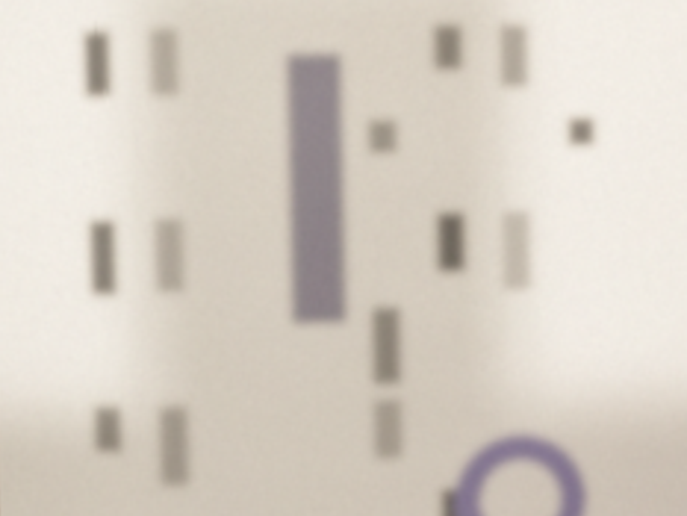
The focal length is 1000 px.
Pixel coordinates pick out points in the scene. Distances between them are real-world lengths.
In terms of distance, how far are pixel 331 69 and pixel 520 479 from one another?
0.034 metres

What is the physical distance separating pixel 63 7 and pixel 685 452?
0.190 ft

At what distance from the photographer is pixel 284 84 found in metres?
0.074

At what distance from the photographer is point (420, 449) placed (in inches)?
3.01

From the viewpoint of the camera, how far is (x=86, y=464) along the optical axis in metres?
0.077

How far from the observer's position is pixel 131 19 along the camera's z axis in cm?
7.3

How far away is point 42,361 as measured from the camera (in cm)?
7.7

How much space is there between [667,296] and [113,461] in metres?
0.044

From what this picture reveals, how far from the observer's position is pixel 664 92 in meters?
0.074

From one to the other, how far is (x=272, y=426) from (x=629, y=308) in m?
0.028

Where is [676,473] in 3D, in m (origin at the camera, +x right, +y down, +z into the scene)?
(0.026, 0.016, 0.077)

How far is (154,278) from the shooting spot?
75 millimetres

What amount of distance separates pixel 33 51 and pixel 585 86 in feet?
0.136

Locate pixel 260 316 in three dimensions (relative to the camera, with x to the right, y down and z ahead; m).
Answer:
(-0.006, 0.004, 0.075)

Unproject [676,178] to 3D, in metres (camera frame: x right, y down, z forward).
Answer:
(0.025, -0.006, 0.075)

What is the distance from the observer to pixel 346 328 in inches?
2.97

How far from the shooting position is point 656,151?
2.95 inches
